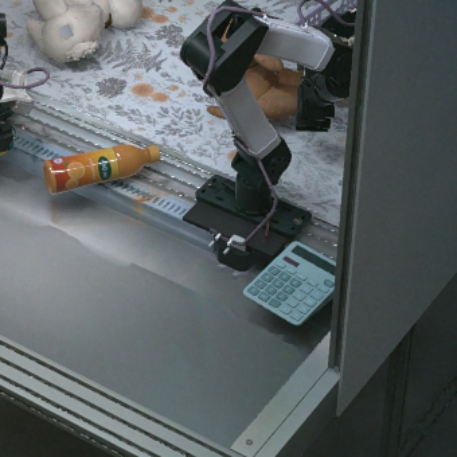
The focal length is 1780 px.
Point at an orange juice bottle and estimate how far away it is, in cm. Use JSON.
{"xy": [128, 165], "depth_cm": 312.3}
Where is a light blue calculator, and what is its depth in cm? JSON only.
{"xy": [291, 280], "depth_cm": 291.7}
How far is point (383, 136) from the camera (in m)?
2.50
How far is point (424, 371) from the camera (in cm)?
380.7
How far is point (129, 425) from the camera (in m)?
2.74
